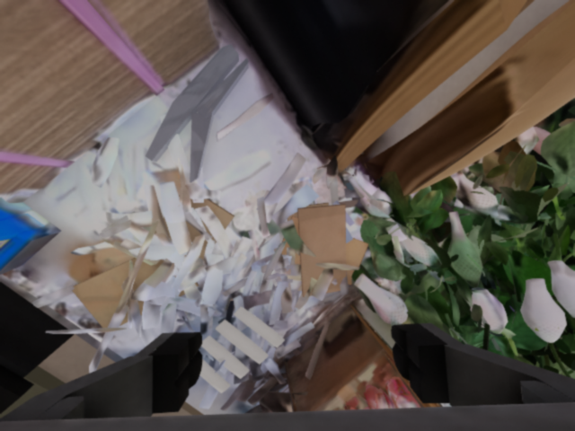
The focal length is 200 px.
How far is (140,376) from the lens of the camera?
0.198 ft

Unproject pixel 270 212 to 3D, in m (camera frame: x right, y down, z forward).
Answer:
(-0.022, -0.004, 0.266)

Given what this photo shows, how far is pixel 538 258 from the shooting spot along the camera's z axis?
281 millimetres

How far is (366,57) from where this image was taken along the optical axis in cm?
12.5

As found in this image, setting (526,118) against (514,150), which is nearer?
(526,118)

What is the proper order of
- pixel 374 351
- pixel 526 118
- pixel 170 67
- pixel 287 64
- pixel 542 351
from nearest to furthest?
pixel 526 118 → pixel 287 64 → pixel 170 67 → pixel 374 351 → pixel 542 351

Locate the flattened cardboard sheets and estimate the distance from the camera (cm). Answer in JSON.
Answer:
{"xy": [515, 103], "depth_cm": 11.0}

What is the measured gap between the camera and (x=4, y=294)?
0.280 m

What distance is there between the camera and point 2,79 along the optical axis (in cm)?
12.4

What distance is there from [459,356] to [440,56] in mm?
124

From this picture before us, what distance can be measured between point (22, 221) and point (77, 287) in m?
0.091

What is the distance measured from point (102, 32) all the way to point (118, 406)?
0.696 feet

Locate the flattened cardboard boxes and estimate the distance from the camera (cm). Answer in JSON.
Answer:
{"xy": [408, 76], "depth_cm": 11.0}

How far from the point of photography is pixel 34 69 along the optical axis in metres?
0.131

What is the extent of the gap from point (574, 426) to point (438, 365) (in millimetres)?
40

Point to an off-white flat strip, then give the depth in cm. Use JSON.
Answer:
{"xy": [225, 330], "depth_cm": 25.3}

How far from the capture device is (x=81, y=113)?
0.178 m

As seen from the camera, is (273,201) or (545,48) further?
(273,201)

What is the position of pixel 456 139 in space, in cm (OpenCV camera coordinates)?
(12.9, -5.8, 14.9)

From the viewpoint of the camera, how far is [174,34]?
17.7cm
